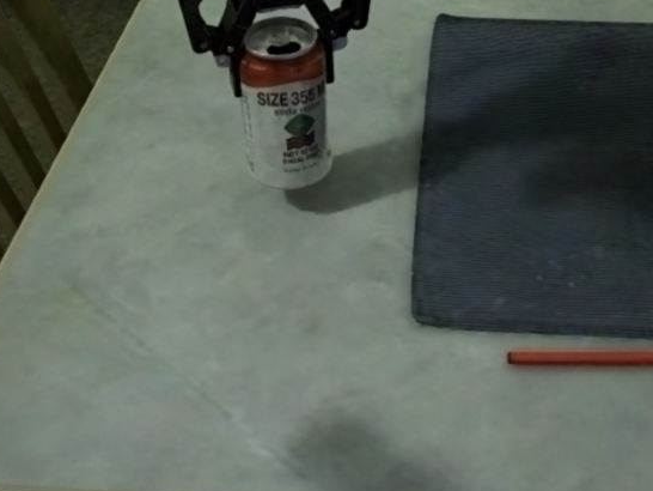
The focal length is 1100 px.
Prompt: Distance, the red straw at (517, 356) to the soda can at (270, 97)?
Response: That's roughly 25.3 cm.

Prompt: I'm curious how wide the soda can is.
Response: Something like 6.2 cm.

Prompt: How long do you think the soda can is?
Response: Around 12.9 cm, longest side.

